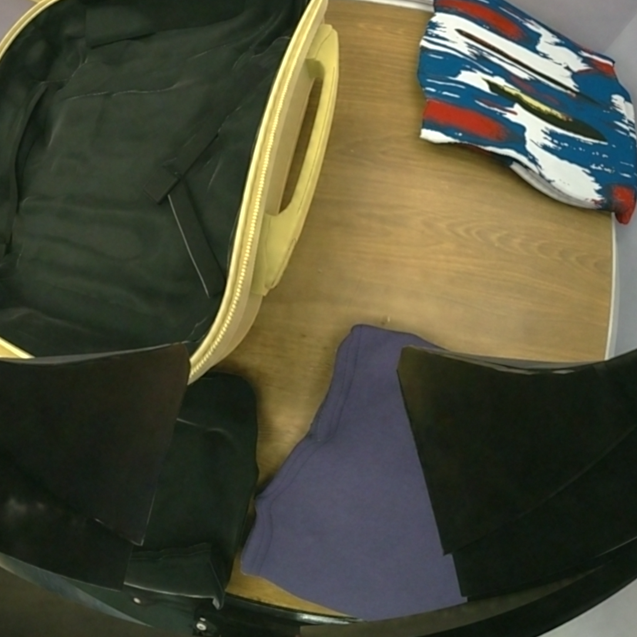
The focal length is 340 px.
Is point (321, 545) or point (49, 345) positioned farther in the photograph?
point (321, 545)

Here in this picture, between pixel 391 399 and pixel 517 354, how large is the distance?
0.129m

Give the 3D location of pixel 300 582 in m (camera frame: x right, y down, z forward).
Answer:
(-0.012, 0.237, 0.245)

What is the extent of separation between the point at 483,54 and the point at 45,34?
0.529 m

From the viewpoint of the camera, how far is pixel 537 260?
0.271 m

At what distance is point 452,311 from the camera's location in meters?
0.274

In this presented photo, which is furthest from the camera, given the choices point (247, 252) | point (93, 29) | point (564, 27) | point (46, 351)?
point (564, 27)

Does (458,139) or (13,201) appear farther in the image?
(13,201)

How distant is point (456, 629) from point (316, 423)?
0.726ft

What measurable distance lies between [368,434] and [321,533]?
0.100 meters

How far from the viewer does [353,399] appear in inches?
9.38

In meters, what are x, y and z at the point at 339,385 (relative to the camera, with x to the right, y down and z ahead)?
(0.015, 0.046, 0.235)

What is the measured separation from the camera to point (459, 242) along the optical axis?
0.903 feet

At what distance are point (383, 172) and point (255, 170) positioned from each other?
0.154m

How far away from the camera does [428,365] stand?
8.7cm

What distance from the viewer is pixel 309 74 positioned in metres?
0.218

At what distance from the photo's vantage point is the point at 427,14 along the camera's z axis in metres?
0.282

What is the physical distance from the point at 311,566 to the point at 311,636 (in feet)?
0.894

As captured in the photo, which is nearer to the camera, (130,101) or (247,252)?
(247,252)

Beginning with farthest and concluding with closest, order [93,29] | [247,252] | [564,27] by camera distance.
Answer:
1. [564,27]
2. [93,29]
3. [247,252]

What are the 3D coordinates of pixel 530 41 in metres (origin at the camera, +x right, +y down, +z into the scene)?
(0.250, -0.307, 0.245)

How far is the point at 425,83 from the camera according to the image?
0.252 meters

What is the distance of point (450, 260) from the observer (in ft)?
0.903
